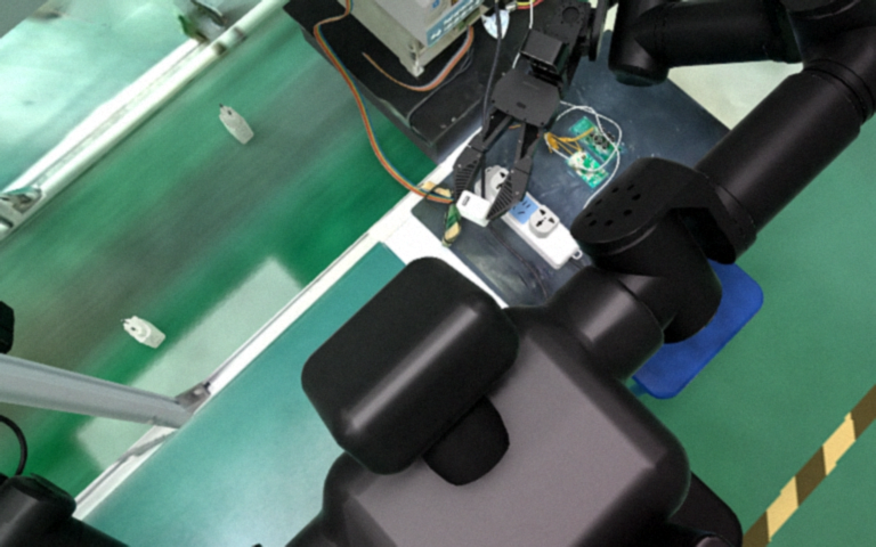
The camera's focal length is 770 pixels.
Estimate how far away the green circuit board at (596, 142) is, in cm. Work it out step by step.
Physical span ≈ 7.6 cm
Endpoints: (576, 122), (610, 156)
Span in the image = √((610 − 576)² + (156 − 122)²) = 48 px
Depth = focal length × physical span / span in the image = 770 × 7.6 / 48 = 121.9 cm
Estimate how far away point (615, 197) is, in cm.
67.2
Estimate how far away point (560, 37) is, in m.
0.92
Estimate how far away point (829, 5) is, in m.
0.69
